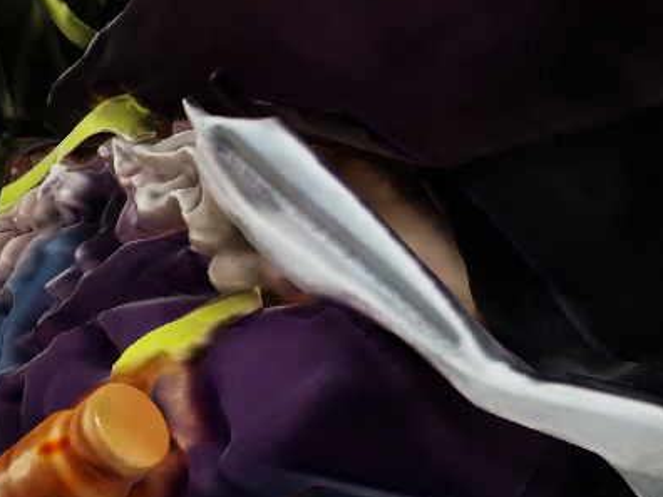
(1) Depth reading at pixel (389, 67)?
Options: 150 centimetres | 48 centimetres | 85 centimetres
Solution: 48 centimetres
(2) Depth reading at pixel (317, 355)?
Options: 9 centimetres | 19 centimetres | 41 centimetres
Solution: 41 centimetres
(3) Depth reading at pixel (278, 427)?
Options: 39 centimetres | 10 centimetres | 20 centimetres | 5 centimetres
Solution: 39 centimetres
(4) Depth reading at pixel (653, 5)?
Options: 24 centimetres | 41 centimetres | 70 centimetres
Solution: 41 centimetres
